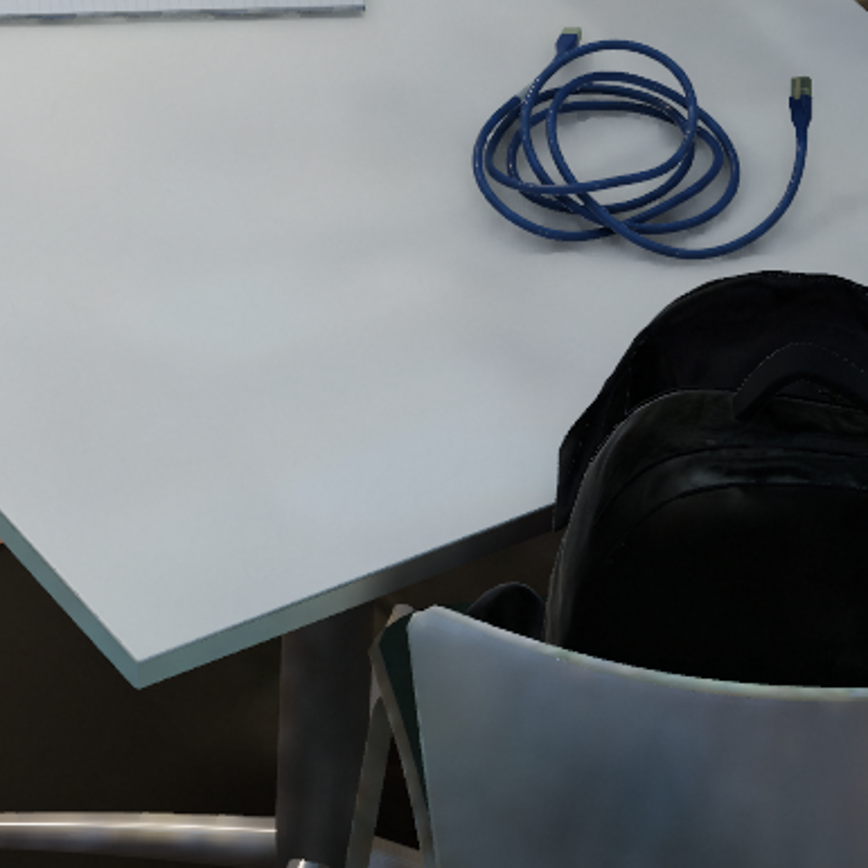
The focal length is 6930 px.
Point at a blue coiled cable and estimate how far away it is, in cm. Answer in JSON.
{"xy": [627, 226], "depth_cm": 436.6}
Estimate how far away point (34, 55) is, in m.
4.52
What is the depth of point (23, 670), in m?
5.14
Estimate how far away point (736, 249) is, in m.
4.36
